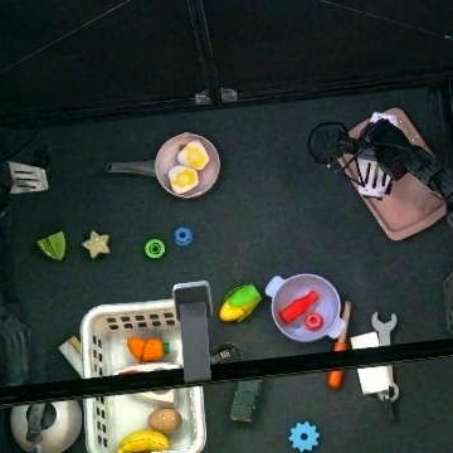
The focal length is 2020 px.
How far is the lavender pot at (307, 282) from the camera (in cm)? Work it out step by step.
True size ≈ 12.6 cm
Edges: (300, 274), (310, 342)
Apparent size = √((310 − 300)² + (342 − 274)²) = 69 px
Distance = focal length × true size ÷ apparent size = 2020 × 12.6 ÷ 69 = 368.9 cm
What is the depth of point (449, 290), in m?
3.57
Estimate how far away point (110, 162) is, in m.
3.67
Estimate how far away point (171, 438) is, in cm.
353.6
